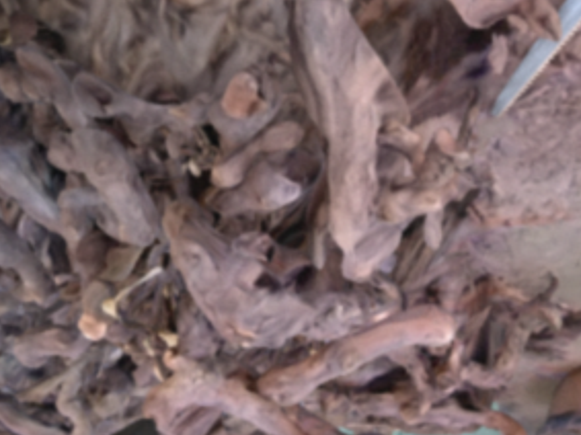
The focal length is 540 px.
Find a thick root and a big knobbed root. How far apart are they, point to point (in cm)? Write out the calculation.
Thick root: at (284, 390), depth ≈ 53.8 cm
Big knobbed root: at (187, 401), depth ≈ 55.9 cm
Offset in the image plane ≈ 10.5 cm
Depth offset = 55.9 - 53.8 = 2.1 cm
Distance = √(offset in the image plane² + depth offset²) = √(10.5² + 2.1²) = 10.7 cm
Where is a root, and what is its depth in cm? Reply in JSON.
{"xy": [319, 5], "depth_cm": 34.6}
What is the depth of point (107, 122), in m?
0.612
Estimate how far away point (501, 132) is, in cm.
73.6
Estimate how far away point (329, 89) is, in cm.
39.0
